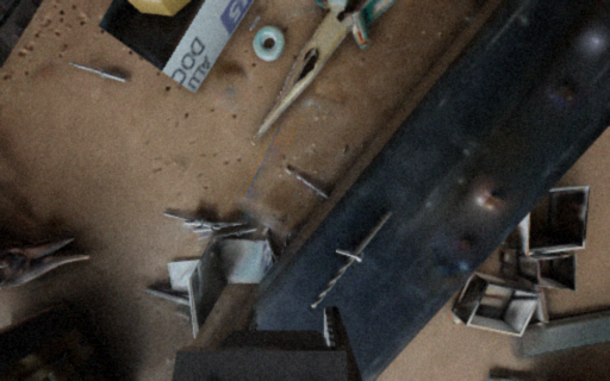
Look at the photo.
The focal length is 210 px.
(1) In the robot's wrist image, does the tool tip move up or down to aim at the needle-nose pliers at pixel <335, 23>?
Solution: up
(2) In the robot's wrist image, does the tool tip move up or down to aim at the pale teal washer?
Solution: up
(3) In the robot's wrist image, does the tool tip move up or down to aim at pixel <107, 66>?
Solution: up
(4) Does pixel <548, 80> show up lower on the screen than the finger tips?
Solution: no
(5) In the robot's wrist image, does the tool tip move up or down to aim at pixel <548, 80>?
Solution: up
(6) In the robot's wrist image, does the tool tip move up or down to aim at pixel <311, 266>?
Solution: up
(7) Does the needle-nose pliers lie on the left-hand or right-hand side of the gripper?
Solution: right
